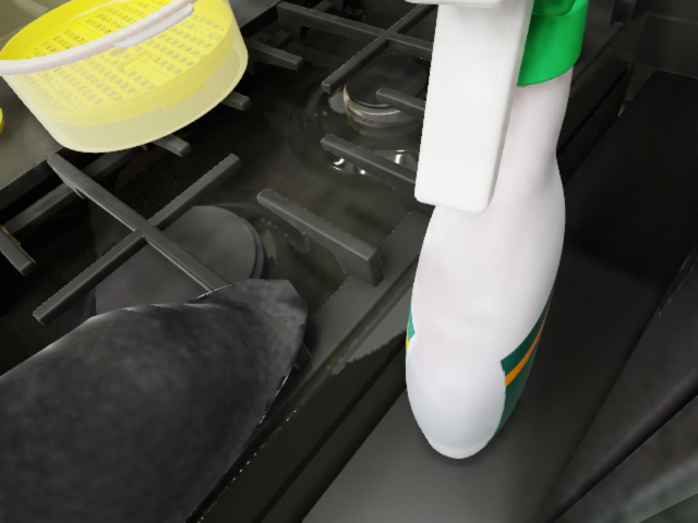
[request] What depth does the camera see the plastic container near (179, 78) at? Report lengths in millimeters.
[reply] 301
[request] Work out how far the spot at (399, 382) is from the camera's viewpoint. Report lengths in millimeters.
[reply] 329
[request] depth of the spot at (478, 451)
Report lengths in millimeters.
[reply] 275
